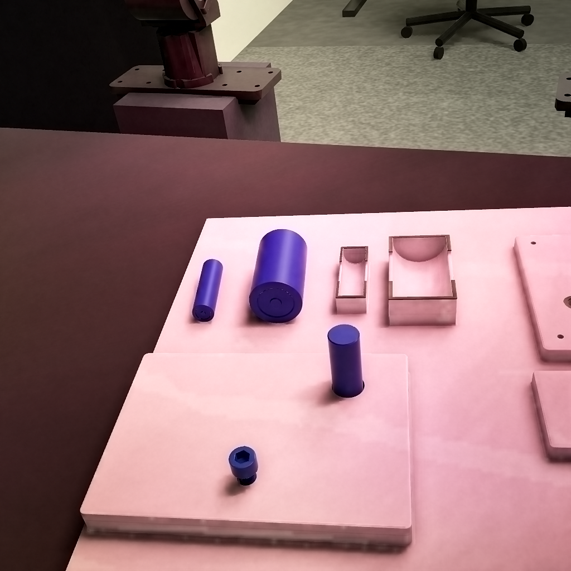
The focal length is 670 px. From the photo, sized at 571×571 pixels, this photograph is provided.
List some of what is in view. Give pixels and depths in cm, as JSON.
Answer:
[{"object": "thin blue cylinder", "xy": [212, 279], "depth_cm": 43.7}, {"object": "small blue bolt", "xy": [240, 460], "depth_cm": 30.5}, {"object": "large blue cylinder", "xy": [269, 279], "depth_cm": 39.7}]

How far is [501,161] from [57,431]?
1.314 ft

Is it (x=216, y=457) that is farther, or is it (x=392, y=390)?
(x=392, y=390)

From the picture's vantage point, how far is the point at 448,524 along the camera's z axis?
294 millimetres

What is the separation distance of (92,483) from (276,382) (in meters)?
0.10

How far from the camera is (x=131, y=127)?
77.5 centimetres

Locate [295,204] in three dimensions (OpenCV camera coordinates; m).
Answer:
(0.008, -0.065, 0.539)

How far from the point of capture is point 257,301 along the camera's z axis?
40.6 centimetres

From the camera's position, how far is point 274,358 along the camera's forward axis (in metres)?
0.37

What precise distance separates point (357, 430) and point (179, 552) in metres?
0.10

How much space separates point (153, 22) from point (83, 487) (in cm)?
56.3

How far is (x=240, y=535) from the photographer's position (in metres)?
0.30

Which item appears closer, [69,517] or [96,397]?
[69,517]

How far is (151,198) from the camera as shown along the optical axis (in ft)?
1.88

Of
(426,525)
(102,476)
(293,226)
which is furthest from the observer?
(293,226)

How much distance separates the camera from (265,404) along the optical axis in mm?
344

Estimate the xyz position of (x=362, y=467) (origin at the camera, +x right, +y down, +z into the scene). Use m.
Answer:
(0.035, 0.083, 0.307)

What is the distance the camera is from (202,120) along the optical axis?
734 mm
